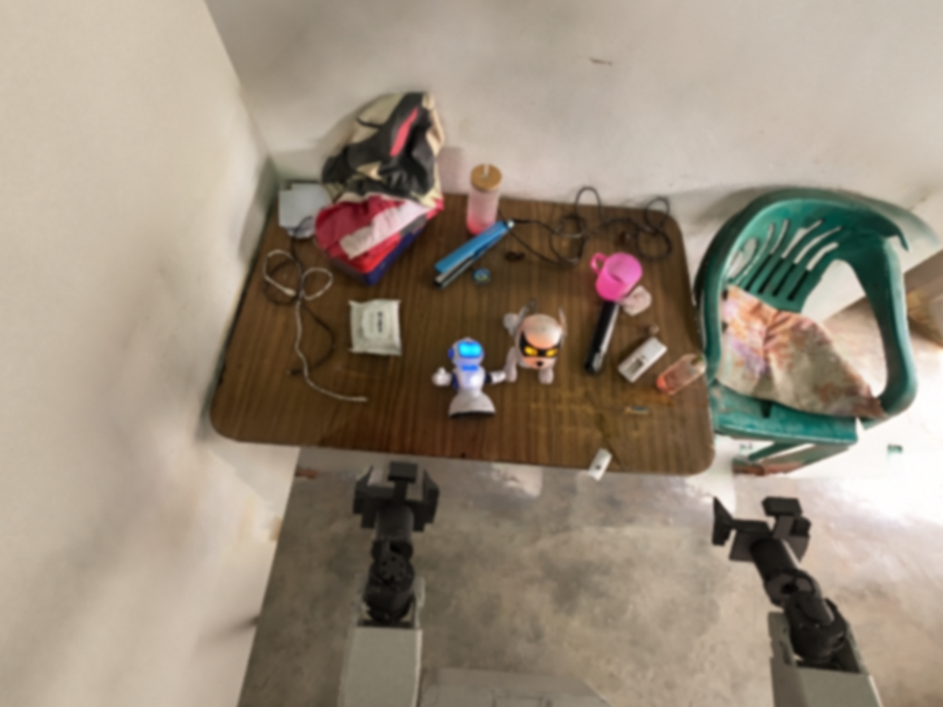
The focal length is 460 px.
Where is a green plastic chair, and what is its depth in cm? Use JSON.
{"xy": [767, 282], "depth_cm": 133.5}
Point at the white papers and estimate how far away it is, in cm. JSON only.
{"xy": [299, 211], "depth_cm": 118.5}
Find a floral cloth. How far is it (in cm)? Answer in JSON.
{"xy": [808, 375], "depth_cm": 126.5}
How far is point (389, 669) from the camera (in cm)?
55.3
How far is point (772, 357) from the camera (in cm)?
130.6
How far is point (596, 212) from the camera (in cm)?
126.1
